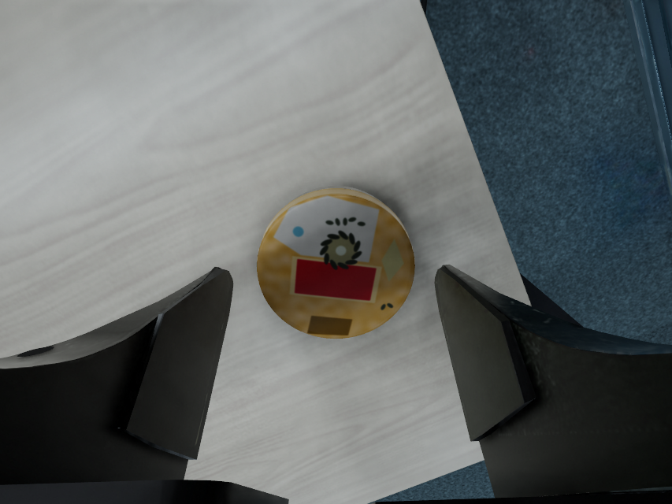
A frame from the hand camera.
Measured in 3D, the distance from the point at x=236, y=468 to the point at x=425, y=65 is 25.0 cm.
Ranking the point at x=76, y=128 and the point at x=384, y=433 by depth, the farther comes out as the point at x=384, y=433.
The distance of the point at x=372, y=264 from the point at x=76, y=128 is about 13.9 cm.
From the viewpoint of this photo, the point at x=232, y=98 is 15.2 cm away.
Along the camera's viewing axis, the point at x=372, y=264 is 15.4 cm out.
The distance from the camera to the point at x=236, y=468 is 23.0 cm.
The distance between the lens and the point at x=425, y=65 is 14.8 cm.
